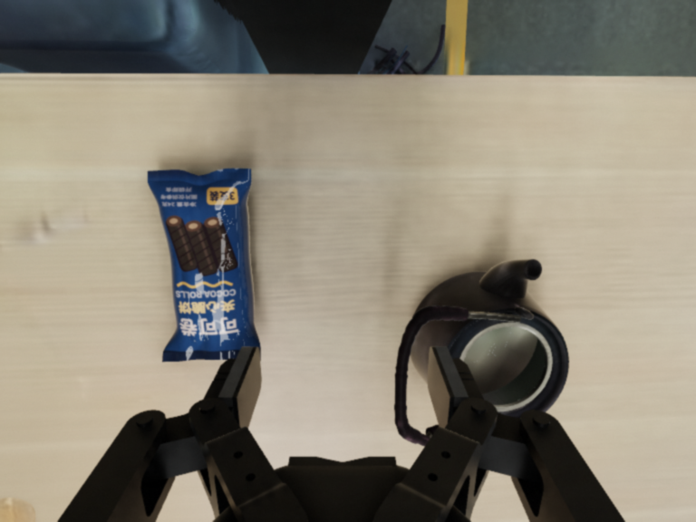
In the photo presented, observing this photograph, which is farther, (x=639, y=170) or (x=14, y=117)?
(x=639, y=170)

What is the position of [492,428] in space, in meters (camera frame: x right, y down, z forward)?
(0.046, 0.053, 0.134)

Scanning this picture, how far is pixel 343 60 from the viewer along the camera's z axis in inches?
22.11

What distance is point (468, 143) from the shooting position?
0.27 m

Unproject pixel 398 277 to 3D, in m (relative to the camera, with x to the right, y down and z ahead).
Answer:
(0.035, 0.012, 0.288)

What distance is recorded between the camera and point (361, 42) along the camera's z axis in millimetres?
474

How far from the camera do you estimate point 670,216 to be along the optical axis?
0.960ft

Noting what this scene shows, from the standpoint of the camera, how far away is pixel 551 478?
0.372 feet

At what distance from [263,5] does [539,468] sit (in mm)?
420

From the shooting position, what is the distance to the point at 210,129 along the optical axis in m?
0.26

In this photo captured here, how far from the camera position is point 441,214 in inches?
11.03

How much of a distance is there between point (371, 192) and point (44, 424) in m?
0.28

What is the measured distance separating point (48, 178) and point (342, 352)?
21.7cm

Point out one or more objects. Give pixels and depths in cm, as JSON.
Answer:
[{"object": "blue snack packet", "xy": [223, 307], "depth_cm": 25.3}]

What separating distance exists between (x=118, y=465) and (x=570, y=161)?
29.4 cm

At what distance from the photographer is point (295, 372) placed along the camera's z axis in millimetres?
298
